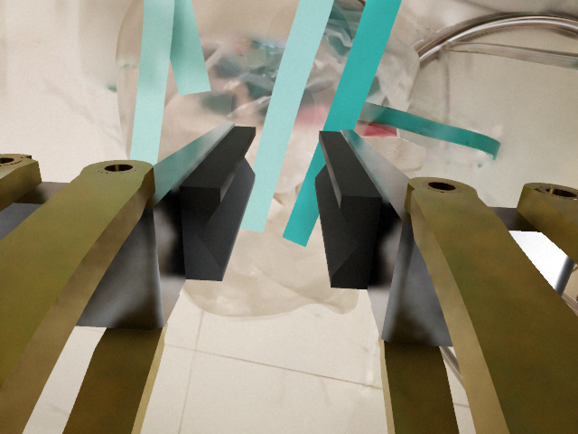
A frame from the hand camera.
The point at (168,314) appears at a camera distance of 6 cm.
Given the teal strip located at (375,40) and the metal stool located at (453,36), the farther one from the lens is the metal stool.
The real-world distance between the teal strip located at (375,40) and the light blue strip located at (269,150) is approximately 7 cm.
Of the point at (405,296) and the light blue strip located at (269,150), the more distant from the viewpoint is the light blue strip located at (269,150).
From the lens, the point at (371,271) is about 7 cm away.
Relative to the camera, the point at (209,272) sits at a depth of 7 cm.
